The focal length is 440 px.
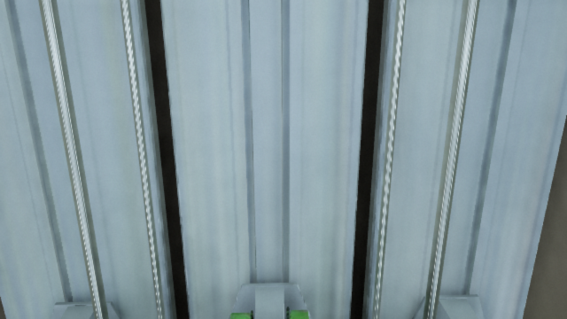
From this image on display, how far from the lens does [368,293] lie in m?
0.18

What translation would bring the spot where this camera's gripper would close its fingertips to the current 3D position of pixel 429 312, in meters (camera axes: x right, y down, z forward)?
(0.037, -0.029, -0.053)

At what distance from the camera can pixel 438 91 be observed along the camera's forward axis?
0.508 feet

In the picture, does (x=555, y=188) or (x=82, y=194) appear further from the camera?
(x=555, y=188)

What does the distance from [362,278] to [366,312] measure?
0.01 m

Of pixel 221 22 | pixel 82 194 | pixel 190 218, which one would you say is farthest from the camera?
pixel 190 218

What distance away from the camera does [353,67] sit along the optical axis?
15.1 centimetres

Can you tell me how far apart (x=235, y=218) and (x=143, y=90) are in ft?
0.19

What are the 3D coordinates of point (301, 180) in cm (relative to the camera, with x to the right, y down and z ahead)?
(0.7, 0.8, 16.4)

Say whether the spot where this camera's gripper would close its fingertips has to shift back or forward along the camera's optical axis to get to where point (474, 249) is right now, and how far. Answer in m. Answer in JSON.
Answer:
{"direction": "forward", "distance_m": 0.025}

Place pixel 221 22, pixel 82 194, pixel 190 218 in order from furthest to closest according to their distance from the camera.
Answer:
pixel 190 218
pixel 221 22
pixel 82 194

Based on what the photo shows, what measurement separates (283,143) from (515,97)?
0.273ft

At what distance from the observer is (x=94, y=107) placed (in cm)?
15.3

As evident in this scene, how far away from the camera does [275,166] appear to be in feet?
0.53

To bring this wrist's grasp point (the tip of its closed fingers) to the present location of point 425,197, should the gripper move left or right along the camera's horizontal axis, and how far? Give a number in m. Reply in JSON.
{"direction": "right", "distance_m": 0.058}

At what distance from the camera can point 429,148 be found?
16.2 cm

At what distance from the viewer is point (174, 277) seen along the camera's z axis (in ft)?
0.62

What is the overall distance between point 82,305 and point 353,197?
115mm

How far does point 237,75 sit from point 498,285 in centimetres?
13.6

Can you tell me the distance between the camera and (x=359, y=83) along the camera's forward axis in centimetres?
15.3

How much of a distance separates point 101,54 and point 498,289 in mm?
177

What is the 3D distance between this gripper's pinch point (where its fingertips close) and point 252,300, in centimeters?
2.7

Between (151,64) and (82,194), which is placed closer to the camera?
(82,194)

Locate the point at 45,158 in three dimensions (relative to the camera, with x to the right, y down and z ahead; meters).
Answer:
(-0.085, 0.000, 0.159)

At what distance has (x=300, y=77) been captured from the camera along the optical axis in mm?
151

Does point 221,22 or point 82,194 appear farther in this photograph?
point 221,22

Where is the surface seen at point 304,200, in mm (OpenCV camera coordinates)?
(8, 16, 167)
